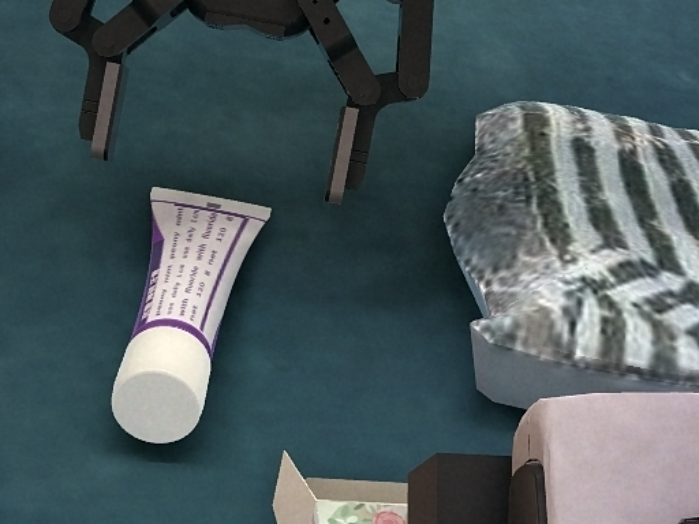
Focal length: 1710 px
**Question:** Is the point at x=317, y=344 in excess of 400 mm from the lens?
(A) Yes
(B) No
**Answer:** (A)

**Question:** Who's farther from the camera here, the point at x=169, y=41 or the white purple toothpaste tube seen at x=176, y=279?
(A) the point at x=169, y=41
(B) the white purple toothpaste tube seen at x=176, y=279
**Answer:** (A)

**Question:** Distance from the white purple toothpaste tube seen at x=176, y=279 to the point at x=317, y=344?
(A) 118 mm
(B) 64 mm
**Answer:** (B)

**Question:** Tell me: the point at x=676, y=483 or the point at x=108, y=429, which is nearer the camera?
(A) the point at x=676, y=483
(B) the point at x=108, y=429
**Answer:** (A)

